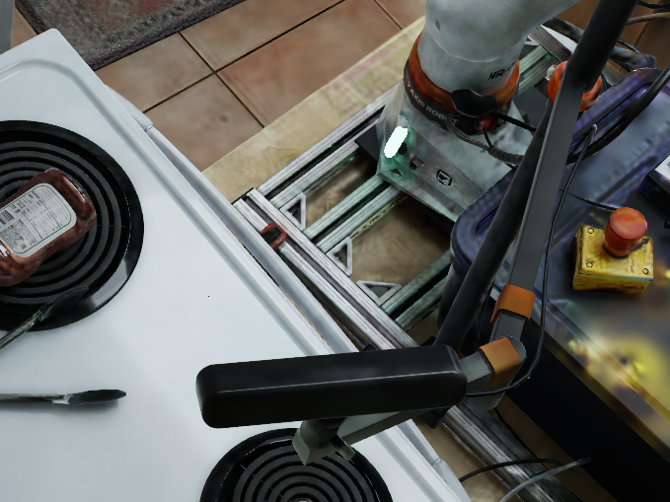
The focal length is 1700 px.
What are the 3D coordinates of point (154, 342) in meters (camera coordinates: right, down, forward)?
(-0.181, 0.092, 1.699)

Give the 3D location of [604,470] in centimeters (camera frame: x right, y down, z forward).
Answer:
(29.5, 24.1, 185.6)

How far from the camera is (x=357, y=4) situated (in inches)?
121.51

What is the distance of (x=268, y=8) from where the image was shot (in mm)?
3041

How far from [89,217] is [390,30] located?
146.9cm

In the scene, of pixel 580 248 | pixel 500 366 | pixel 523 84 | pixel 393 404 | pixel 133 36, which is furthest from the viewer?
pixel 133 36

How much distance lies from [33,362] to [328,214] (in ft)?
1.47

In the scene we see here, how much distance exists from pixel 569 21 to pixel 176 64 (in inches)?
26.70

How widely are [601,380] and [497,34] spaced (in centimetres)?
36.5

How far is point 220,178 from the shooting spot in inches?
78.86

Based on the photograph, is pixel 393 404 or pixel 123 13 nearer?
pixel 393 404

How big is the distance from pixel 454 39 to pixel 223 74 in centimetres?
129.4

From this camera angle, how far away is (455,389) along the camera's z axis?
110.4 cm

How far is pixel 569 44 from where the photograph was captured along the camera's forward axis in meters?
2.16

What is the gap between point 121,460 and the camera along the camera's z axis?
1.63 metres

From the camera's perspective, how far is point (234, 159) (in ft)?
6.63

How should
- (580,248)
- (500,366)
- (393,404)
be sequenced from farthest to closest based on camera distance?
(580,248) → (500,366) → (393,404)

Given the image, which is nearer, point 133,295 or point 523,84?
point 133,295

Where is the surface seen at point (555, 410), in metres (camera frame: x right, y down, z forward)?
(0.240, 0.174, 1.851)

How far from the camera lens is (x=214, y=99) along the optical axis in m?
2.92

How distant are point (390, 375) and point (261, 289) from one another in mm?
660

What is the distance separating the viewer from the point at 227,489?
163.9cm

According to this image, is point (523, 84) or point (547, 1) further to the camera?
point (523, 84)
